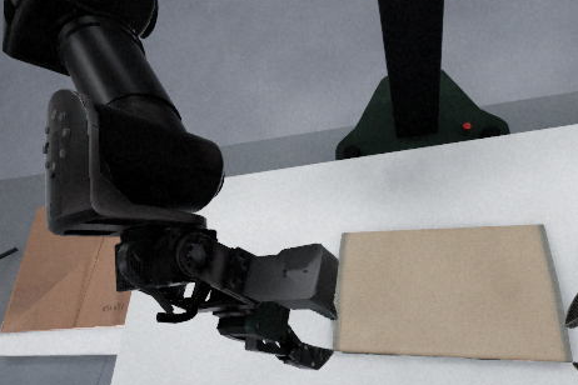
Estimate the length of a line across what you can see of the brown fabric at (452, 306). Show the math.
Actual span: about 20.7 cm
Edges: (452, 227), (452, 357)
Apparent span = 357 - 227 = 130 px
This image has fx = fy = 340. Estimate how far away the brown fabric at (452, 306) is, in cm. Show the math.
Depth = focal length * actual span / apparent span = 340 * 20.7 / 130 = 54.1 cm
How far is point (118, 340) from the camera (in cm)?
144.6
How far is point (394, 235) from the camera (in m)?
0.587
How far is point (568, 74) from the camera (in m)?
1.523
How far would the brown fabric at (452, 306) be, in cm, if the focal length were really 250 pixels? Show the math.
Depth = focal length * actual span / apparent span = 250 * 20.7 / 130 = 39.8 cm
